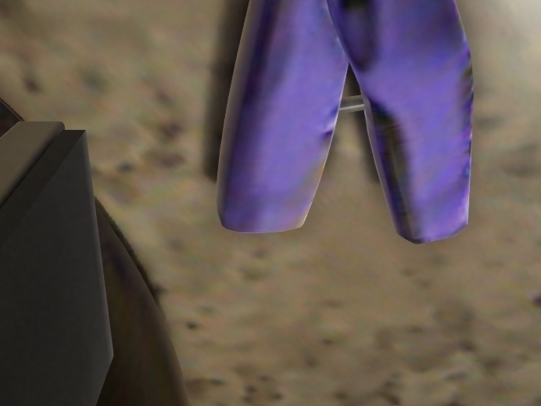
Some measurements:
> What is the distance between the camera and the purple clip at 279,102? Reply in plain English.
Maybe 10.4 cm.
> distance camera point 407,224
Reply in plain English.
About 11.5 cm from the camera.
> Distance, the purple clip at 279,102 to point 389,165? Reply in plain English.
Best guess: 1.9 cm.
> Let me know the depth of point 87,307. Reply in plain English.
About 7.0 cm from the camera.
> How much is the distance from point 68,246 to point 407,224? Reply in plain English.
Around 6.3 cm, point to point.
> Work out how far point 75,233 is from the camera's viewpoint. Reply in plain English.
Its depth is about 6.6 cm.
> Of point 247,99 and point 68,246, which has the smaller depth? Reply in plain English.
Pretty sure it's point 68,246.
